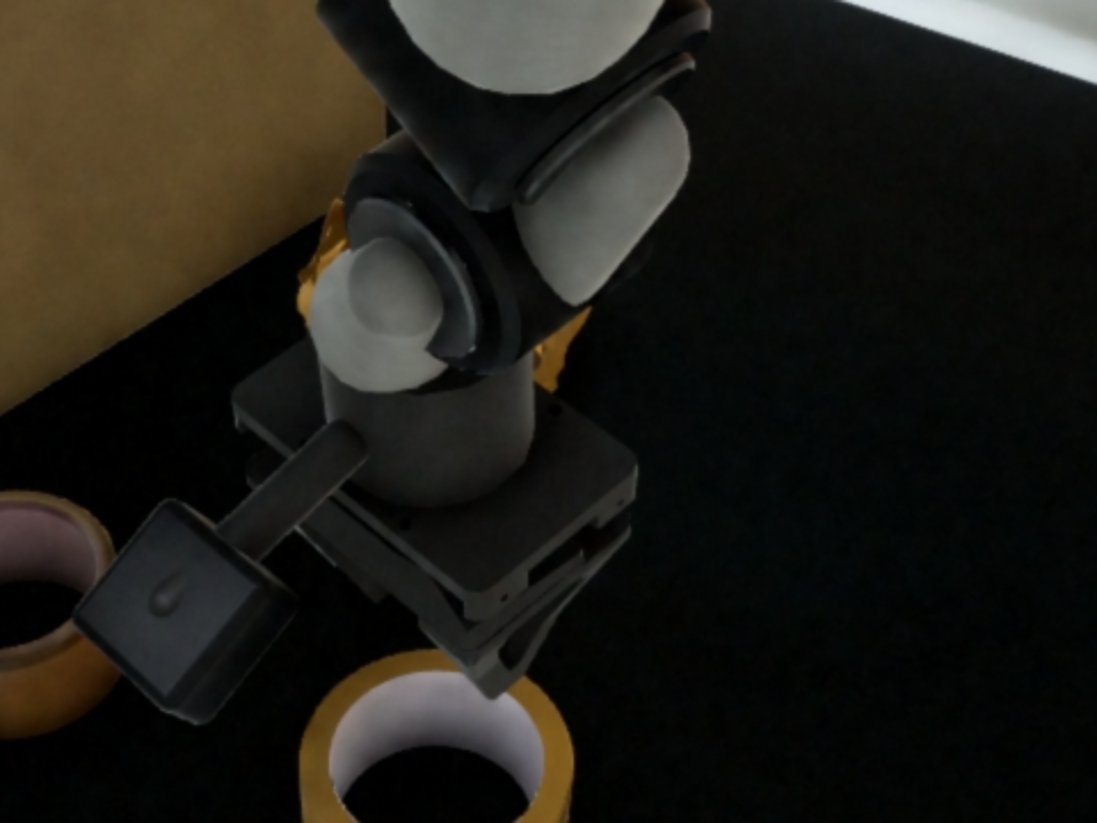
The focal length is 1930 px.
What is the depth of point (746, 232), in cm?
93.9
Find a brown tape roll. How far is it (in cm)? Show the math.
Position in the image: (332, 748)
Edge pixels: (302, 798), (571, 798)
Apparent span = 571 − 302 = 269 px
True span ≈ 9.2 cm
Distance from the camera = focal length × true span ÷ apparent span = 1930 × 9.2 ÷ 269 = 66.0 cm
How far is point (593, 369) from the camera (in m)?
0.871
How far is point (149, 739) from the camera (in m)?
0.727
